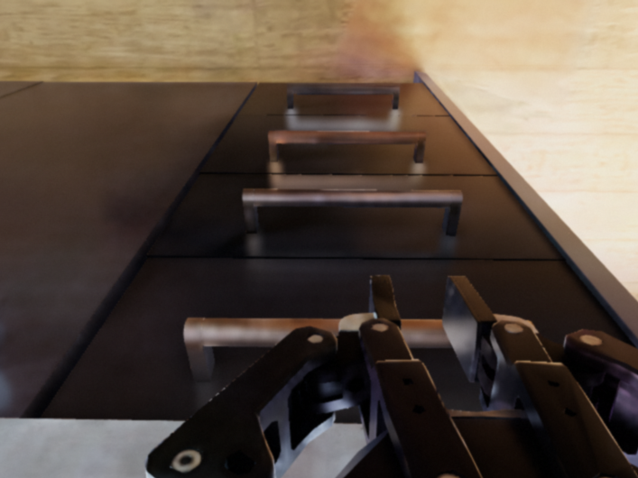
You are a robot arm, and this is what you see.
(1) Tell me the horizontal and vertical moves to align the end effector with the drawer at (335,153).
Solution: You'd go 31 millimeters left and 2 millimeters up.
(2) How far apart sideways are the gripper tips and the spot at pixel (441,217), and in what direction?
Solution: That's 61 millimeters right.
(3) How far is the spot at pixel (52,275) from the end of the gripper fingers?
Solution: 258 millimeters from the fingertips.
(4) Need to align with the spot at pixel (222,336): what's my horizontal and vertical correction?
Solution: I'd say 86 millimeters left and 36 millimeters down.
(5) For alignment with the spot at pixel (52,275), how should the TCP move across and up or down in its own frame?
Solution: The gripper should go 225 millimeters left and 44 millimeters down.
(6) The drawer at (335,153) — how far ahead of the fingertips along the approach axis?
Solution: Estimated 366 millimeters.
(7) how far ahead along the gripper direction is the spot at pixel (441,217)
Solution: Something like 214 millimeters.
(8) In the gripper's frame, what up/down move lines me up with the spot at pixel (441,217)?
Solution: For the arm to point straight at the spot at pixel (441,217), its up/down shift in the end effector's frame is 30 millimeters down.
